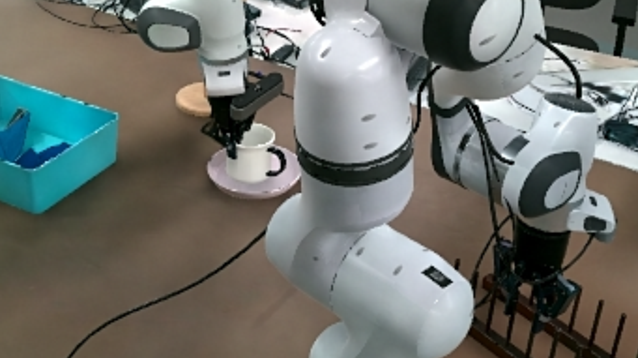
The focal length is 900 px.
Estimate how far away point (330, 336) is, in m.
1.018
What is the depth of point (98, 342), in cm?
133.8
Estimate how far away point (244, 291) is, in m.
1.461
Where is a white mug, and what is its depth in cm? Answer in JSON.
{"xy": [259, 162], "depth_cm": 169.8}
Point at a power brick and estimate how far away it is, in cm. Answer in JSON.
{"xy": [623, 134], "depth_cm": 196.7}
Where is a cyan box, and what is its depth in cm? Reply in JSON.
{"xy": [47, 111], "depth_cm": 181.6}
